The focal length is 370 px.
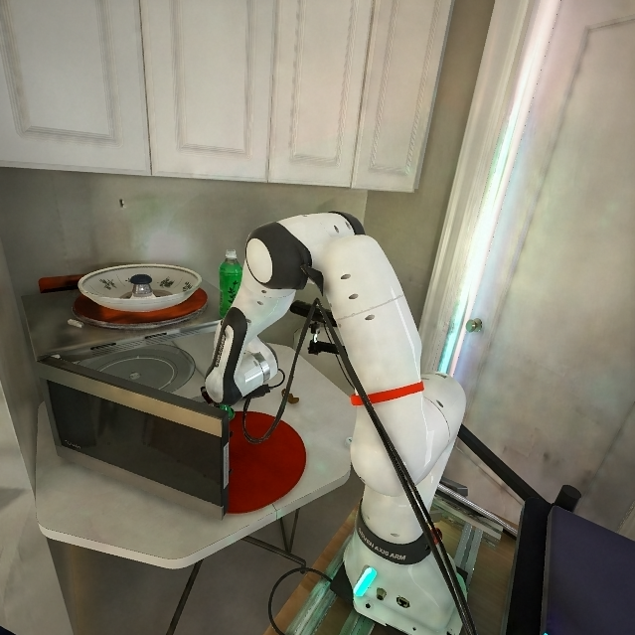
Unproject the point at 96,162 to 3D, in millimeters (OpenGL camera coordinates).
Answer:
(-532, 374, -889)

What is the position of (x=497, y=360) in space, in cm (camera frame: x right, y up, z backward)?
(75.3, -17.9, -154.5)

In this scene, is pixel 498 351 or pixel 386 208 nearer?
pixel 498 351

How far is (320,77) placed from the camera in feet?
3.705

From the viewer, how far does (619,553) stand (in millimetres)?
586

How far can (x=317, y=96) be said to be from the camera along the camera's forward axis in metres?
1.148

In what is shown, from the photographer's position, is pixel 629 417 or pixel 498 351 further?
pixel 498 351

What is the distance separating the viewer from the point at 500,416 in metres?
1.558

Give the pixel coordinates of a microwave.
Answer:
(170, 440)

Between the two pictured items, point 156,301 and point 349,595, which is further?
point 156,301

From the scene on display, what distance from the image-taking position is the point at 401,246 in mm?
1694

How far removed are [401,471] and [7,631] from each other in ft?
1.513

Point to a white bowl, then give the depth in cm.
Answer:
(97, 286), 110.8 cm

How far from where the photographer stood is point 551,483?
4.561ft

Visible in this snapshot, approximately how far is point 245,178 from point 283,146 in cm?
15.9

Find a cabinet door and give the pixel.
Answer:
[314, 110]

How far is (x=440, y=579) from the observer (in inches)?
23.83

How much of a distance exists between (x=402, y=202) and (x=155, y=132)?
3.506 feet

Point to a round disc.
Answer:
(118, 326)

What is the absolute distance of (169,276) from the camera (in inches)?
48.81

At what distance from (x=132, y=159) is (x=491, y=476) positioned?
179.5cm
